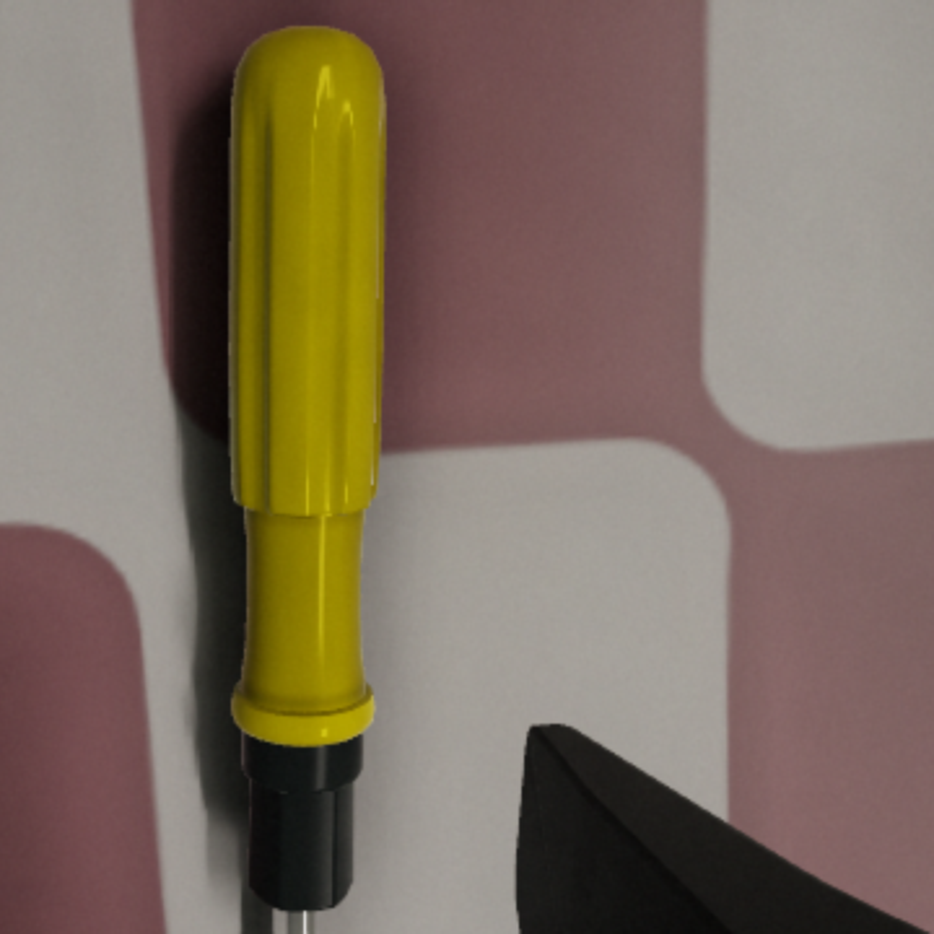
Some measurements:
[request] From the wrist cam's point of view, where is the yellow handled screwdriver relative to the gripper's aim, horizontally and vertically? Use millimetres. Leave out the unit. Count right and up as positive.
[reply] (5, 8)
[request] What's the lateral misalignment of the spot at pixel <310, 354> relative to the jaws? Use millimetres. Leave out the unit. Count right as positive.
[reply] 5
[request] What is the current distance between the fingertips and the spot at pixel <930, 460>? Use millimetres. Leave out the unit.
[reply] 114
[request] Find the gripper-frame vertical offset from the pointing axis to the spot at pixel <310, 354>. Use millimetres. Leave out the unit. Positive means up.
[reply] 10
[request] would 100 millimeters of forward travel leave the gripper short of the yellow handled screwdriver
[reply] no
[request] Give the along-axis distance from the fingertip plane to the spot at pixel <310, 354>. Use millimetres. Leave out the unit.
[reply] 66
